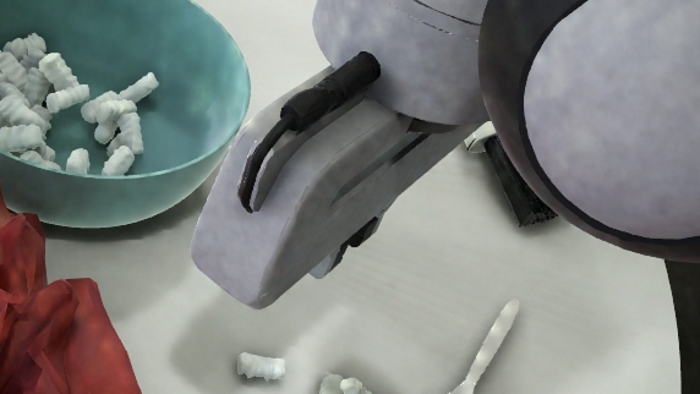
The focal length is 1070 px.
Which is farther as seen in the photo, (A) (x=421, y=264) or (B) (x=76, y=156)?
(A) (x=421, y=264)

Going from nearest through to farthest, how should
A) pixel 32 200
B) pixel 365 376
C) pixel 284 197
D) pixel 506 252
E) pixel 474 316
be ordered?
pixel 284 197
pixel 32 200
pixel 365 376
pixel 474 316
pixel 506 252

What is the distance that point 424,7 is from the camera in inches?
14.07

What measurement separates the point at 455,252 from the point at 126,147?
0.670 ft

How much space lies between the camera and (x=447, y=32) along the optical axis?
0.361 meters

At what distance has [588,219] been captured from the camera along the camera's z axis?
26.7 cm

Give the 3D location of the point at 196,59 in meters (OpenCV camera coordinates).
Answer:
(-0.090, -0.081, 0.632)

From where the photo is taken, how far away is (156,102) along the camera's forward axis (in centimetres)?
64.1

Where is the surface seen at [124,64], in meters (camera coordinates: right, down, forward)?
(-0.135, -0.079, 0.647)

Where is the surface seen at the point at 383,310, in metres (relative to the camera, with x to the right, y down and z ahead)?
(0.019, 0.064, 0.598)

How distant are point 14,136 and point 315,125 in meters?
0.244

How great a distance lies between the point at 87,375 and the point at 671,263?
5.192 ft

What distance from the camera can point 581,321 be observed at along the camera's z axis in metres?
0.640

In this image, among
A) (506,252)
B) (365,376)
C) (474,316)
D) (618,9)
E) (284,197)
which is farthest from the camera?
(506,252)

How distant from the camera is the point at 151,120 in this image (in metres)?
0.634

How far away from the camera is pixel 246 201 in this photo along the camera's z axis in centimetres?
36.1

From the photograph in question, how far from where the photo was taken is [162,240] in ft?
1.917

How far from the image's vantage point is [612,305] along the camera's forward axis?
2.158 ft

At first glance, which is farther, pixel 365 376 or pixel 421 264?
pixel 421 264

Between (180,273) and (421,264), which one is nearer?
(180,273)

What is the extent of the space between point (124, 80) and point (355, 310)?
7.82 inches

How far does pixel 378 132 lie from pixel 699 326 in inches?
61.02

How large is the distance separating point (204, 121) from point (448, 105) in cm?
26.9
